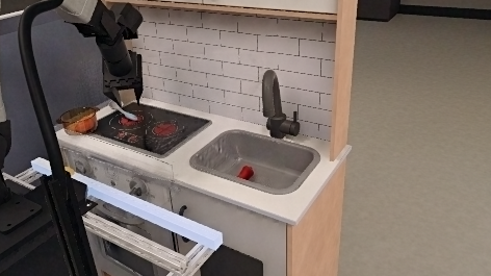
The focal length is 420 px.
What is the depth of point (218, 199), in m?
0.795
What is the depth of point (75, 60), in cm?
124.3
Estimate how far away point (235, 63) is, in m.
0.981
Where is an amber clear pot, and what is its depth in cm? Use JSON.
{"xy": [79, 127], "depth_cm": 99.8}
